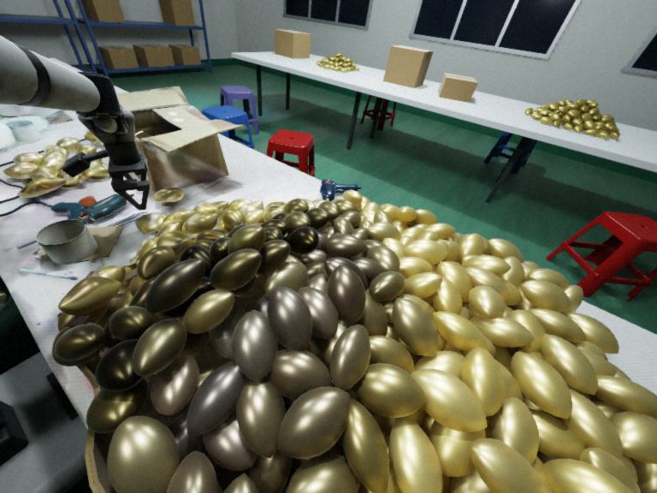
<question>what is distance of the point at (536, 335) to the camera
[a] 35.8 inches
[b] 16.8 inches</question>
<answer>b</answer>
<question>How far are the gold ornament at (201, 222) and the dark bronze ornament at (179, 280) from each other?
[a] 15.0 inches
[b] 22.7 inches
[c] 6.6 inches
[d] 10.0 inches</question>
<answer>d</answer>
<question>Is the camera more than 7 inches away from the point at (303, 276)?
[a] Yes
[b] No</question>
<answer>a</answer>
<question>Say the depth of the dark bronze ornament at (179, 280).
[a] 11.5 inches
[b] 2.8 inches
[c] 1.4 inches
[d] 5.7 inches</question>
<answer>a</answer>
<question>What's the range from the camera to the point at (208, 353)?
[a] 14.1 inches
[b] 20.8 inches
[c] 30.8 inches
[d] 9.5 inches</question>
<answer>a</answer>
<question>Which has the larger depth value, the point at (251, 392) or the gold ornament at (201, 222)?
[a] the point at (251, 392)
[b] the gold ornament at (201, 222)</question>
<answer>b</answer>
